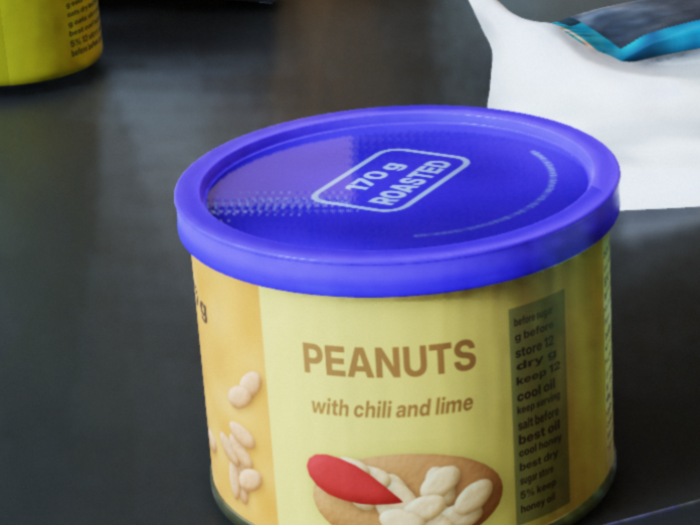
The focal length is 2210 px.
dist the spot at pixel (403, 305) to the spot at pixel (237, 41)?
A. 266.6 centimetres
B. 137.8 centimetres
C. 71.2 centimetres
D. 36.8 centimetres
D

depth of the spot at pixel (52, 172)
A. 90.2 centimetres
B. 45.7 centimetres
C. 126.6 centimetres
D. 64.2 centimetres
D

Distance from camera: which is greater, the spot at pixel (488, 513) or the spot at pixel (237, 41)?
A. the spot at pixel (237, 41)
B. the spot at pixel (488, 513)
A

How far do you reckon the spot at pixel (491, 190) is from the spot at pixel (488, 513)?
A. 6.2 centimetres
B. 11.7 centimetres
A

Distance from camera: which is greater, the spot at pixel (0, 247) or the spot at pixel (491, 190)?
A. the spot at pixel (491, 190)
B. the spot at pixel (0, 247)
B

